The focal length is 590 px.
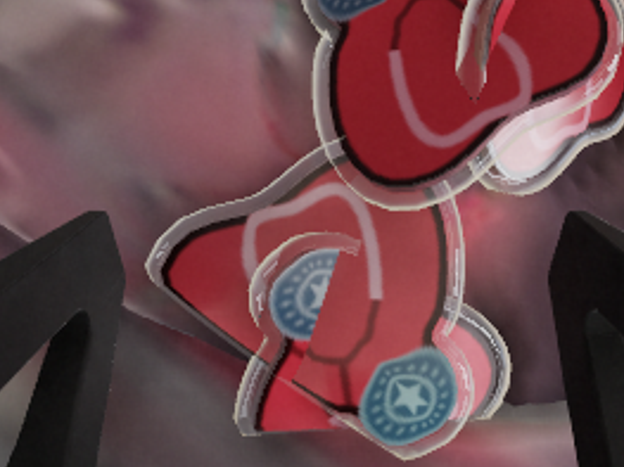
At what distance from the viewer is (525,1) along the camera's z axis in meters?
0.09

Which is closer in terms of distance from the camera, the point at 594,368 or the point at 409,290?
the point at 594,368

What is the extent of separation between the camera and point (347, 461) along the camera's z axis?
10.5cm

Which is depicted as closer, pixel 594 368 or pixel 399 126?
pixel 594 368

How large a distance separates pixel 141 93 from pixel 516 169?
0.07 m

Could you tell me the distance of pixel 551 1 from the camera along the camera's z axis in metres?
0.09

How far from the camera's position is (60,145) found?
12.9cm

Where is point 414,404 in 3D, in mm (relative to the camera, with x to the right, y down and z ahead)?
(17, 29, 98)

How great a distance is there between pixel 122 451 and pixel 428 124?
0.07 m

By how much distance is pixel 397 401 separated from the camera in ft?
0.32

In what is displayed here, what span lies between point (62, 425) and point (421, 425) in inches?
2.28

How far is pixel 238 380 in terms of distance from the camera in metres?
0.12

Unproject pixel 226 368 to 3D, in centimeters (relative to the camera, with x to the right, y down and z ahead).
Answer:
(-1.8, 2.9, 12.3)

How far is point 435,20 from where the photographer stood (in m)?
0.10

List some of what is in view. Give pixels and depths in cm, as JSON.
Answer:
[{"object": "loose red heart", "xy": [383, 309], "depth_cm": 9.7}]

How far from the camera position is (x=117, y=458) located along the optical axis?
3.69 inches

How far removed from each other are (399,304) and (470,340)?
2.1cm
